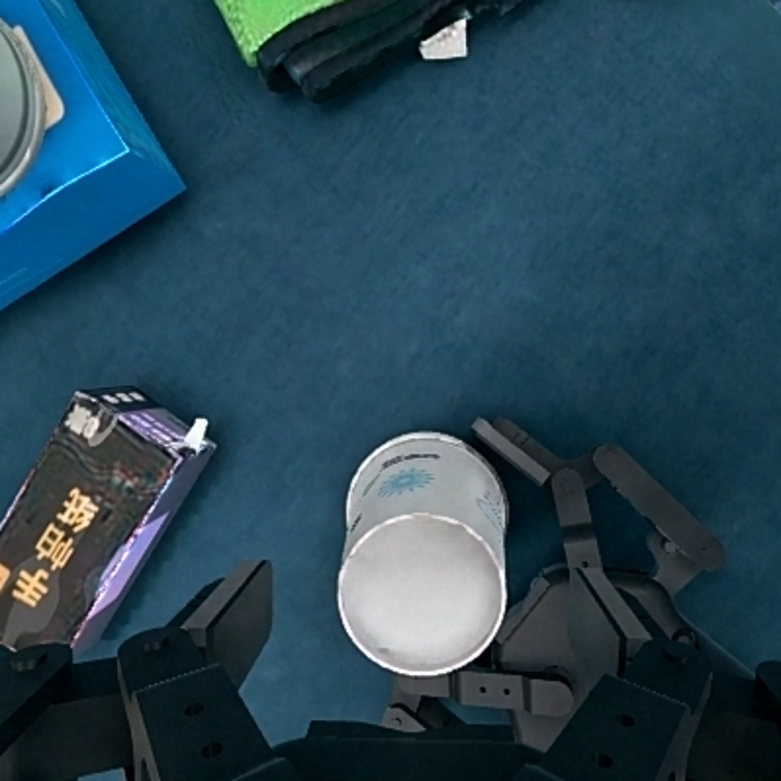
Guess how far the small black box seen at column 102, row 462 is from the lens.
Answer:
20.6 centimetres.
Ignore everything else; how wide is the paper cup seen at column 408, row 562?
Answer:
4.7 centimetres wide.
